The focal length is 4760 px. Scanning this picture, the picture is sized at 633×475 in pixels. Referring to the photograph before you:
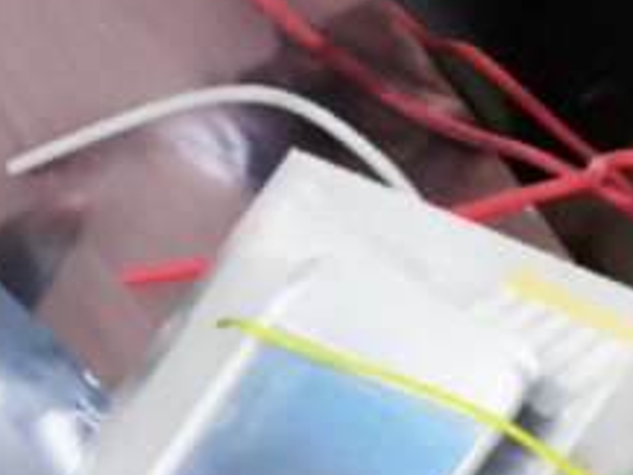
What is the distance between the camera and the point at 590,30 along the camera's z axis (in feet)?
5.097

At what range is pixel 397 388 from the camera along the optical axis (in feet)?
3.434

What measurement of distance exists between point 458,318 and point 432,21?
1.831 feet

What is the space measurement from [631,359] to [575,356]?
0.044ft

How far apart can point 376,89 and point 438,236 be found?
0.394 feet

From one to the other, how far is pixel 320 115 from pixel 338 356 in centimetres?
11.1

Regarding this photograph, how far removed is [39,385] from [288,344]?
0.227 feet

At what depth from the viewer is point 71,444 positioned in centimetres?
108.8

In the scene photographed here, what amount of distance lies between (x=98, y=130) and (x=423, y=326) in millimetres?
160

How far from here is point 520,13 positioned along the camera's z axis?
1.537 m

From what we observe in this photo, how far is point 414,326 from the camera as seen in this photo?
105.4 cm

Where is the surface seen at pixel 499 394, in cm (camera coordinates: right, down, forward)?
(4.0, 3.4, 103.7)

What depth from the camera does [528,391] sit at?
103.9cm

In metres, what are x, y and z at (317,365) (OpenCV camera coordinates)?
(0.000, 0.028, 1.057)

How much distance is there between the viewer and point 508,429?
3.371ft

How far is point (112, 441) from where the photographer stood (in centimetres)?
108.6

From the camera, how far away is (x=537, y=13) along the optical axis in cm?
152.6

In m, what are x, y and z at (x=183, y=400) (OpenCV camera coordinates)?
(-0.030, 0.037, 1.085)
